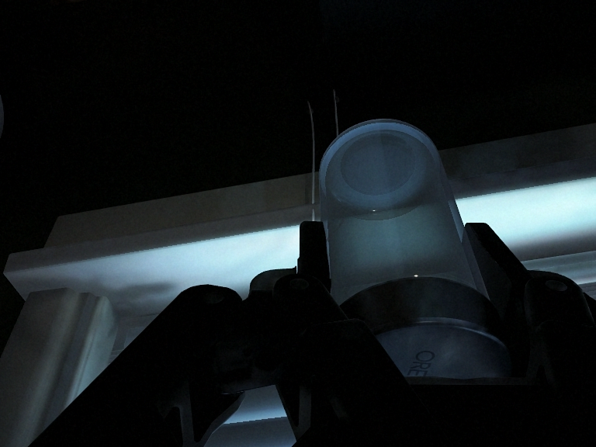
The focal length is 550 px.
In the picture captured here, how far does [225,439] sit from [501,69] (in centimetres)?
38.1

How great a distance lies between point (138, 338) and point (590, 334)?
0.081m

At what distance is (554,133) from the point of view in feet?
1.282

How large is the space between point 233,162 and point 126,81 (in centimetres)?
26.5

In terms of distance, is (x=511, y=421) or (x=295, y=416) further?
(x=295, y=416)

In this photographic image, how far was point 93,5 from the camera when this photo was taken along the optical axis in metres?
0.946

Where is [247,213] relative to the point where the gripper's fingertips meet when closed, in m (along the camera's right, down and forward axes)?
(-0.064, -0.017, 0.221)

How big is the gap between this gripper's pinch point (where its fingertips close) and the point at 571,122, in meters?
0.335

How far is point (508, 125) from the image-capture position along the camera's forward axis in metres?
0.446

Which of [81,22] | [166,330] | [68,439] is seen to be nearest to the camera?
[68,439]

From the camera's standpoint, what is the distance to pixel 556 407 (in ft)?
0.276

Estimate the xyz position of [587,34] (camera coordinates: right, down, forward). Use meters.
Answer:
(0.243, -0.158, 0.460)

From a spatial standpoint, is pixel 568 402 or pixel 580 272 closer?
pixel 568 402

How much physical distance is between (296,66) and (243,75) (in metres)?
0.060

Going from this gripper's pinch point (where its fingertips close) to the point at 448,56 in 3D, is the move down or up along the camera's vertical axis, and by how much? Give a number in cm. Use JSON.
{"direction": "up", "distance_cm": 15.2}

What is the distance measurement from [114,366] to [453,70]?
44.6 cm

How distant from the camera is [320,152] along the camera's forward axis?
0.469 meters

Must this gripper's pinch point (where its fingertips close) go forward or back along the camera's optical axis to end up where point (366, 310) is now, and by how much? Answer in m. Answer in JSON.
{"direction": "back", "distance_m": 0.047}

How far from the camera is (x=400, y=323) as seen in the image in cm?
11.6

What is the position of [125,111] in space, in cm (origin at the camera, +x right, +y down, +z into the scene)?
(-19.0, -12.3, 60.4)

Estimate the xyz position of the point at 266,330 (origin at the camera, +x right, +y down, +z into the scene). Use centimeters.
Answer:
(-0.7, 2.3, 11.6)

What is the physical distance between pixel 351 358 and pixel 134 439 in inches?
1.37

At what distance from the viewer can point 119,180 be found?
0.498 metres

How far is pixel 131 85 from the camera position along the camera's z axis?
2.145 ft

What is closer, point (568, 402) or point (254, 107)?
point (568, 402)

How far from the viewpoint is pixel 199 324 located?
0.349ft

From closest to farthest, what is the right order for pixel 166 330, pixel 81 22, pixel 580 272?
pixel 166 330 < pixel 580 272 < pixel 81 22
